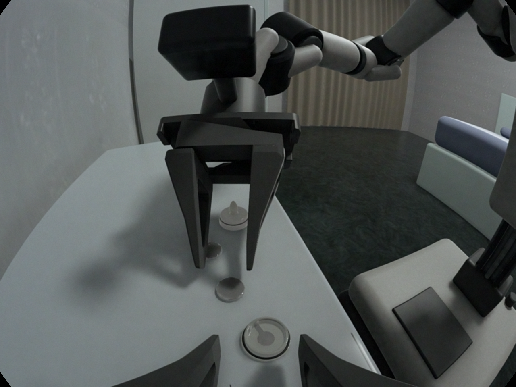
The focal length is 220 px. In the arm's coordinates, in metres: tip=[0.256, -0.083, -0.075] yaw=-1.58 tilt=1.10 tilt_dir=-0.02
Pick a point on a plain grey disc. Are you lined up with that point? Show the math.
Plain grey disc: pixel (229, 291)
Spot straight below the gripper: (259, 351)
Offset right in the image ≈ -0.019 m
Offset up in the image ≈ 0.045 m
Image right, in the arm's axes = (cos(yaw), sin(yaw)) = (cos(-1.58), sin(-1.58)) = (-0.009, -1.000)
Image up, in the arm's axes = (-sin(yaw), cos(yaw)) = (1.000, -0.009)
Move = offset right × image right + offset up × image up = -0.019 × (-0.009, -1.000) + 0.045 × (1.000, -0.009) = (0.045, 0.019) m
New position = tip + move = (0.256, -0.083) + (0.045, 0.019) = (0.301, -0.064) m
Length of the move = √(0.045² + 0.019²) = 0.049 m
Lined up (within 0.02 m)? 0.049 ≥ 0.02, so no
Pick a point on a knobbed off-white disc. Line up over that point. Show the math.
Knobbed off-white disc: pixel (232, 213)
Spot straight below the gripper: (259, 351)
Offset right in the image ≈ -0.024 m
Offset up in the image ≈ 0.126 m
Image right, in the arm's axes = (cos(yaw), sin(yaw)) = (cos(-1.58), sin(-1.58)) = (-0.009, -1.000)
Image up, in the arm's axes = (-sin(yaw), cos(yaw)) = (1.000, -0.009)
Move = offset right × image right + offset up × image up = -0.024 × (-0.009, -1.000) + 0.126 × (1.000, -0.009) = (0.126, 0.023) m
New position = tip + move = (0.256, -0.083) + (0.126, 0.023) = (0.382, -0.060) m
Length of the move = √(0.126² + 0.023²) = 0.128 m
Lined up before the move (within 0.02 m)? 0.128 ≥ 0.02, so no
